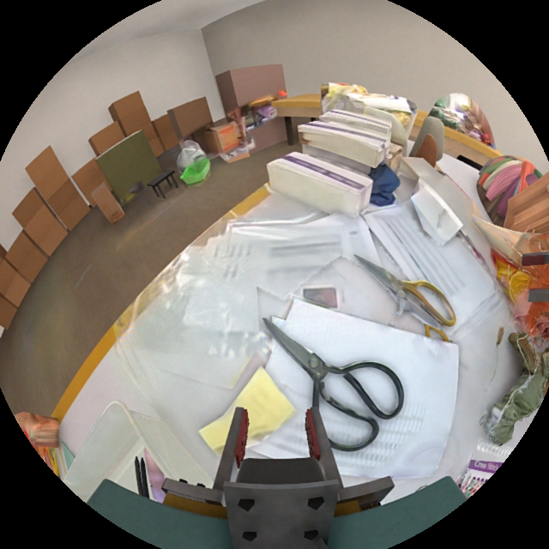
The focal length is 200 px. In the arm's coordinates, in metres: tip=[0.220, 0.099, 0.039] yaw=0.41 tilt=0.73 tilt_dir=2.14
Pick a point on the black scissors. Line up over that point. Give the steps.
Black scissors: at (305, 358)
Spot straight below the gripper: (290, 409)
Error right in the image: about 0.022 m
Error up in the image: about 0.068 m
Image right, in the arm's axes = (cos(yaw), sin(yaw)) = (cos(0.41), sin(0.41)) = (0.917, 0.399)
Image up, in the arm's axes = (-sin(yaw), cos(yaw)) = (-0.399, 0.917)
Move = error right * image right + error up * image up = 0.022 * (0.917, 0.399) + 0.068 * (-0.399, 0.917) = (-0.007, 0.071) m
Goal = tip + move = (0.220, 0.099) + (-0.007, 0.071) = (0.213, 0.170) m
Distance to move = sqrt((-0.007)^2 + 0.071^2) = 0.071 m
Lined up to begin with (within 0.02 m)? 0.071 >= 0.02, so no
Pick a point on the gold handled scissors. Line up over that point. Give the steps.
Gold handled scissors: at (380, 274)
Spot straight below the gripper: (290, 409)
Error right in the image: about 0.159 m
Error up in the image: about 0.190 m
Image right, in the arm's axes = (cos(yaw), sin(yaw)) = (cos(0.41), sin(0.41)) = (0.917, 0.399)
Image up, in the arm's axes = (-sin(yaw), cos(yaw)) = (-0.399, 0.917)
Move = error right * image right + error up * image up = 0.159 * (0.917, 0.399) + 0.190 * (-0.399, 0.917) = (0.070, 0.238) m
Goal = tip + move = (0.220, 0.099) + (0.070, 0.238) = (0.290, 0.337) m
Distance to move = sqrt(0.070^2 + 0.238^2) = 0.248 m
Lined up to begin with (within 0.02 m)? 0.248 >= 0.02, so no
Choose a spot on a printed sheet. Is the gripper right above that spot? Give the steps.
Printed sheet: at (425, 422)
Spot straight below the gripper: (290, 409)
Error right in the image: about 0.186 m
Error up in the image: about -0.054 m
Image right, in the arm's axes = (cos(yaw), sin(yaw)) = (cos(0.41), sin(0.41)) = (0.917, 0.399)
Image up, in the arm's axes = (-sin(yaw), cos(yaw)) = (-0.399, 0.917)
Move = error right * image right + error up * image up = 0.186 * (0.917, 0.399) + (-0.054) * (-0.399, 0.917) = (0.192, 0.025) m
Goal = tip + move = (0.220, 0.099) + (0.192, 0.025) = (0.412, 0.124) m
Distance to move = sqrt(0.192^2 + 0.025^2) = 0.194 m
Lined up (within 0.02 m)? 0.194 >= 0.02, so no
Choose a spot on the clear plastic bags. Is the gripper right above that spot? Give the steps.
Clear plastic bags: at (208, 316)
Spot straight below the gripper: (290, 409)
Error right in the image: about -0.132 m
Error up in the image: about 0.141 m
Image right, in the arm's axes = (cos(yaw), sin(yaw)) = (cos(0.41), sin(0.41)) = (0.917, 0.399)
Image up, in the arm's axes = (-sin(yaw), cos(yaw)) = (-0.399, 0.917)
Move = error right * image right + error up * image up = -0.132 * (0.917, 0.399) + 0.141 * (-0.399, 0.917) = (-0.177, 0.077) m
Goal = tip + move = (0.220, 0.099) + (-0.177, 0.077) = (0.043, 0.176) m
Distance to move = sqrt((-0.177)^2 + 0.077^2) = 0.193 m
Lined up (within 0.02 m)? 0.193 >= 0.02, so no
